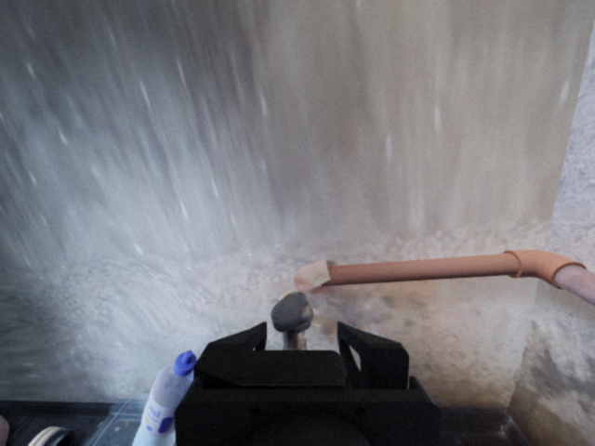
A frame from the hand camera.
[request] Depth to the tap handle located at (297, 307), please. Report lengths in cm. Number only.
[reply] 18.9
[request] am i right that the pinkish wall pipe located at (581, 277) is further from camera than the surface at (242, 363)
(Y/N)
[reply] Y
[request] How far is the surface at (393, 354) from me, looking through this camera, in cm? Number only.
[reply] 11.4
